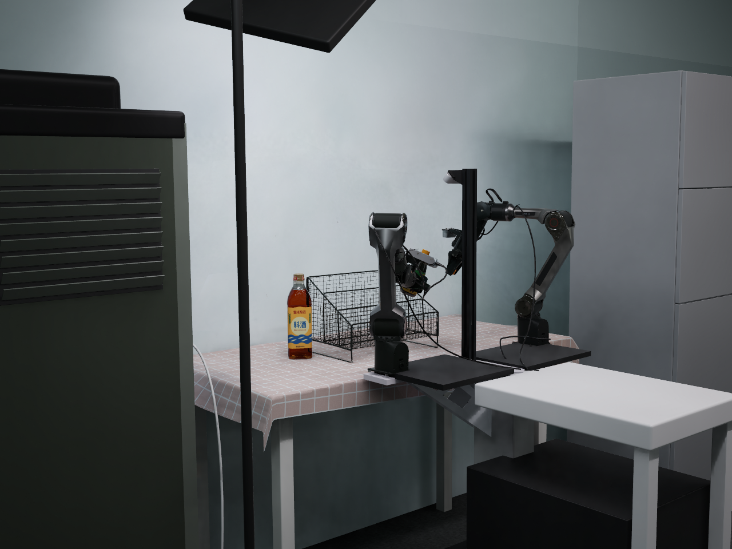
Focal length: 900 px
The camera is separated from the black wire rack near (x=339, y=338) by 2.72 meters.
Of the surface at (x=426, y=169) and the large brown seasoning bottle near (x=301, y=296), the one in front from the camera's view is the large brown seasoning bottle near (x=301, y=296).
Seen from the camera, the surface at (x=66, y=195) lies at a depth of 2.06 meters.
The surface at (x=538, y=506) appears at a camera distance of 2.23 meters.
